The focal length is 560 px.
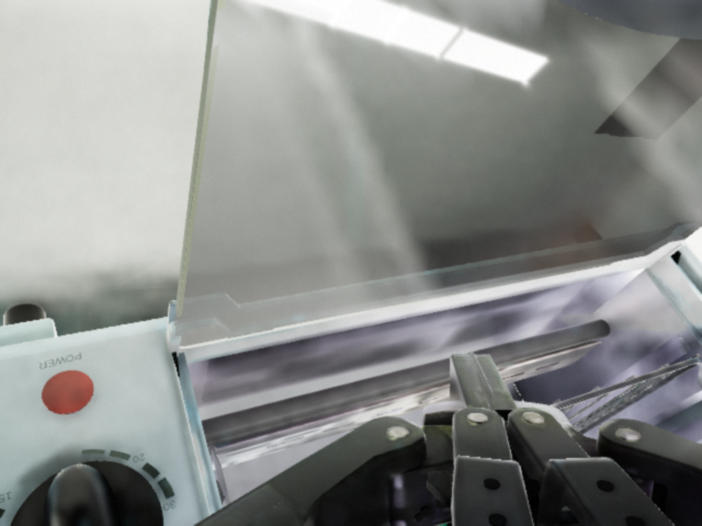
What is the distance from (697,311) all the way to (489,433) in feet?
0.70

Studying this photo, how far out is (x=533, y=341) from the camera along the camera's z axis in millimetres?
297

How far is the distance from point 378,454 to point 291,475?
0.057 feet

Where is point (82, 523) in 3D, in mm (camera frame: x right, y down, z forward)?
(-61, 59, 127)

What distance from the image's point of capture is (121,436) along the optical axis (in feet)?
0.51

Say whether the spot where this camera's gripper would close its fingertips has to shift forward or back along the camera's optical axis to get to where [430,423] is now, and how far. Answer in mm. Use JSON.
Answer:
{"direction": "back", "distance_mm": 37}

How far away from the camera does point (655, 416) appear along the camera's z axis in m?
0.29

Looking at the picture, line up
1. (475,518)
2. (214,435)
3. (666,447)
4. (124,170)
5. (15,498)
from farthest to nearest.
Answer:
(214,435), (124,170), (15,498), (666,447), (475,518)

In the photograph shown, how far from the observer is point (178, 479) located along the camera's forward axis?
0.505 feet

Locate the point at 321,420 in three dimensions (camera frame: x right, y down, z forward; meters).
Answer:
(-0.012, 0.067, 0.238)

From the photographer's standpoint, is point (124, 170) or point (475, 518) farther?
point (124, 170)

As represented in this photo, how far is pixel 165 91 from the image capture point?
5.80 inches

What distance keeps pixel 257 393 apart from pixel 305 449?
0.277ft

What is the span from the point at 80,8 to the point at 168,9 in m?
0.02

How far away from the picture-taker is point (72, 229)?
0.18m

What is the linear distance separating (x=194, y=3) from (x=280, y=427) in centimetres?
16.8

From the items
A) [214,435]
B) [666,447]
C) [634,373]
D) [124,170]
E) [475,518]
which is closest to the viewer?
[475,518]

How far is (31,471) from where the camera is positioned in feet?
0.48

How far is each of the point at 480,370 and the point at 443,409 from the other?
0.03 m

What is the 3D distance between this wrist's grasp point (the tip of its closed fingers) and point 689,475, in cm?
7.1

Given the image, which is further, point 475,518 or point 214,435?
point 214,435

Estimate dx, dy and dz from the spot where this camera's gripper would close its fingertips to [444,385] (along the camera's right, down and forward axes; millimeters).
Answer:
(10, 21, 97)

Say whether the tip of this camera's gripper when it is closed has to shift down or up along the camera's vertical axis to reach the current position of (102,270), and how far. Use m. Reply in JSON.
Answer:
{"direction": "up", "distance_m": 0.034}

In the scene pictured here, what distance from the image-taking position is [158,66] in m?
0.14

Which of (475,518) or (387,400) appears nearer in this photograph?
(475,518)

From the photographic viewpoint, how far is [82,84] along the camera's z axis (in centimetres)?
13.7

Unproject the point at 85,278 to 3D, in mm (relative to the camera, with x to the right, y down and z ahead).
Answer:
(-95, 6, 198)
